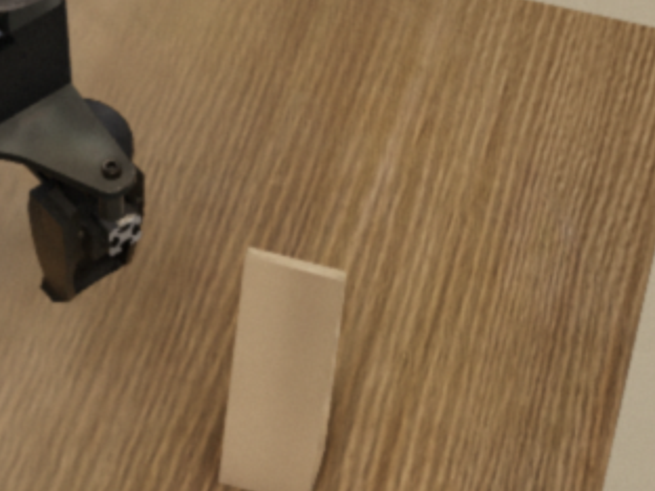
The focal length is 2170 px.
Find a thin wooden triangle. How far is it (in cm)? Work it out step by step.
Position in the image: (292, 347)
Opposite edges: (231, 370), (333, 383)
Size in pixels = √((333 − 231)² + (383 − 370)²) = 103 px
True size ≈ 2.9 cm
Distance = focal length × true size / size in pixels = 2170 × 2.9 / 103 = 61.1 cm
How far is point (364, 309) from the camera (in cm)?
68.2
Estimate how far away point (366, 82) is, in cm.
73.9
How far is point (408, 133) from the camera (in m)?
0.726
